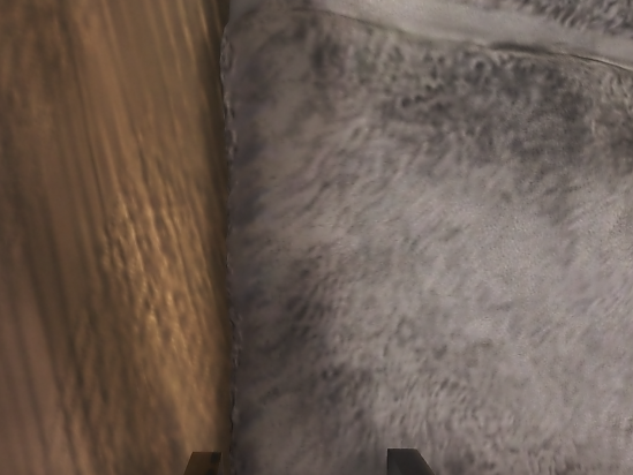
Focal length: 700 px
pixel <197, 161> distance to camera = 170 millimeters.
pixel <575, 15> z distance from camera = 185 millimeters.
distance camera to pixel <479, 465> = 178 millimeters.
